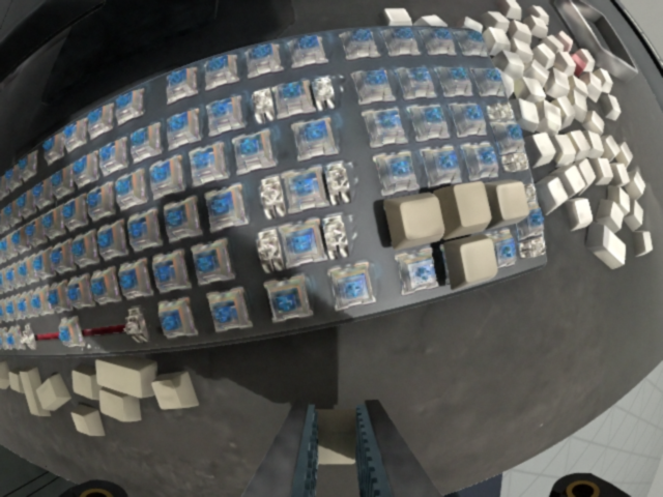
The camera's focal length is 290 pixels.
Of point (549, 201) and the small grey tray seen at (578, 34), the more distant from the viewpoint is the small grey tray seen at (578, 34).
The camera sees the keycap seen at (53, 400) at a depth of 10 centimeters.
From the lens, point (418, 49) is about 11 centimeters away.
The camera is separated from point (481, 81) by 10 centimeters.
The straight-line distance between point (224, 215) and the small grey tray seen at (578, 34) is 34 centimeters.
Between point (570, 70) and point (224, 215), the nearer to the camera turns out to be point (224, 215).
